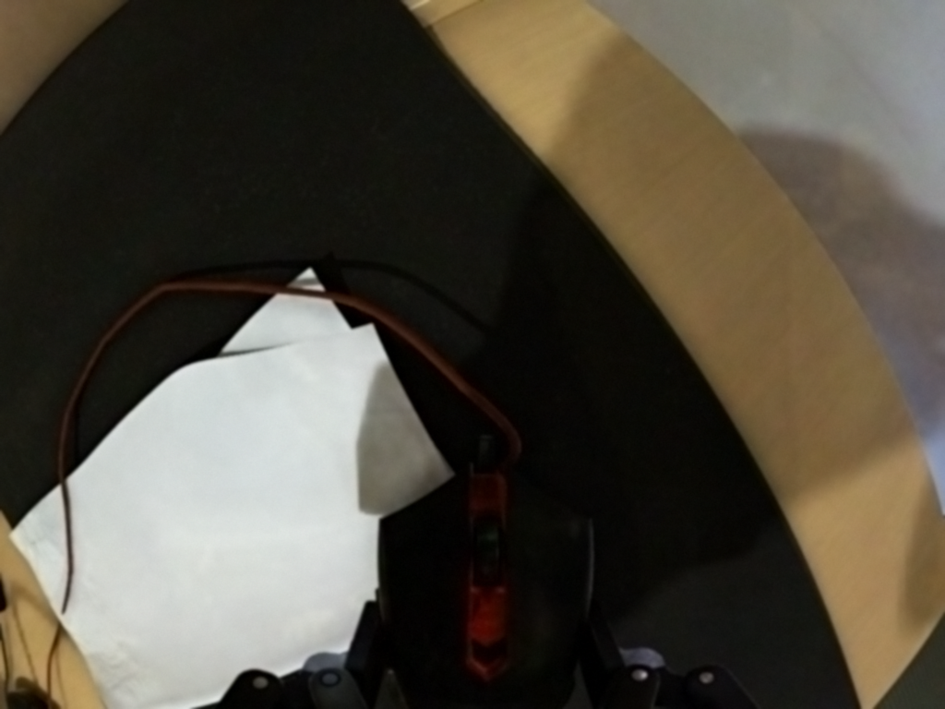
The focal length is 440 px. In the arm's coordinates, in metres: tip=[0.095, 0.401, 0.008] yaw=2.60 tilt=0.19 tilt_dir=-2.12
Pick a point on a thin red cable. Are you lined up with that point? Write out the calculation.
Thin red cable: at (438, 360)
Where the gripper would land: (480, 582)
Gap right in the image: about -0.015 m
Gap up in the image: about 0.091 m
Image right, in the arm's axes = (cos(yaw), sin(yaw)) = (cos(2.60), sin(2.60)) = (-0.857, 0.516)
Image up, in the arm's axes = (-sin(yaw), cos(yaw)) = (-0.516, -0.857)
Move = gap right * image right + gap up * image up = -0.015 * (-0.857, 0.516) + 0.091 * (-0.516, -0.857) = (-0.034, -0.086) m
New position = tip + move = (0.095, 0.401) + (-0.034, -0.086) = (0.061, 0.315) m
Distance to move = sqrt((-0.034)^2 + (-0.086)^2) = 0.092 m
Lined up (within 0.02 m)? 0.092 >= 0.02, so no
